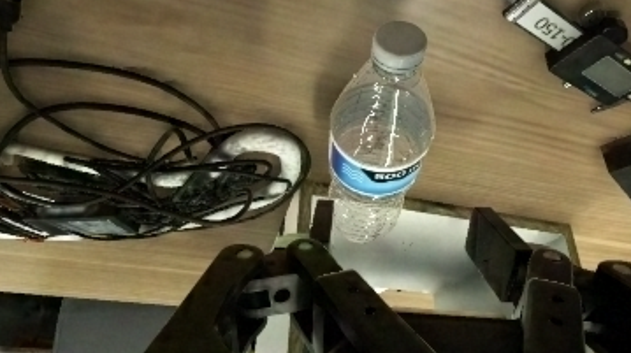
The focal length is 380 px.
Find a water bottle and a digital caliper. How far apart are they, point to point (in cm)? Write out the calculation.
Water bottle: pixel (362, 158), depth: about 22.1 cm
Digital caliper: pixel (624, 74), depth: about 22.0 cm
Gap in the image plane: about 15.8 cm
Depth gap = 22.1 - 22.0 = 0.1 cm
Distance = sqrt(gap in the image plane^2 + depth gap^2) = sqrt(15.8^2 + 0.1^2) = 15.8 cm
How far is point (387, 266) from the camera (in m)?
0.548
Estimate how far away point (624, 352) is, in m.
0.115
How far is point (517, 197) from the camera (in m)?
0.384
